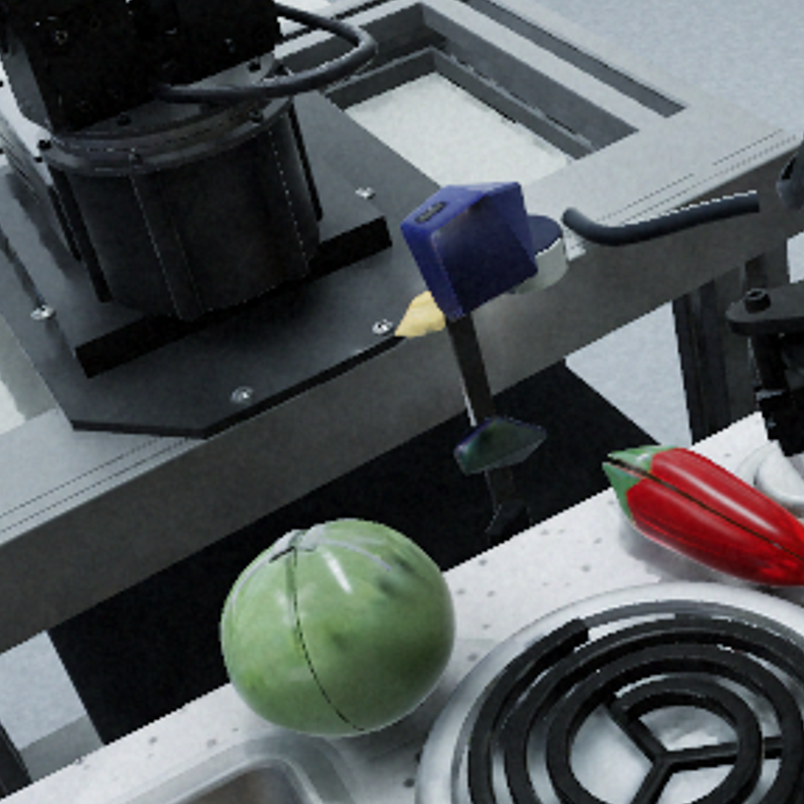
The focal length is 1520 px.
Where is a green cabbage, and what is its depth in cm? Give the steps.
Pixel: (362, 586)
Opposite edges: (280, 538), (436, 683)
Size in pixels = √((436 - 280)² + (683 - 538)²) = 213 px
Actual size ≈ 5.9 cm
Depth = focal length × actual size / size in pixels = 1520 × 5.9 / 213 = 42.1 cm
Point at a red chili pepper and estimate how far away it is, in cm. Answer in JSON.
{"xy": [707, 528], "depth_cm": 45.1}
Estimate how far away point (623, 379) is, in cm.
145.7
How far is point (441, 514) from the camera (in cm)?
70.9
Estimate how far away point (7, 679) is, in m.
1.272
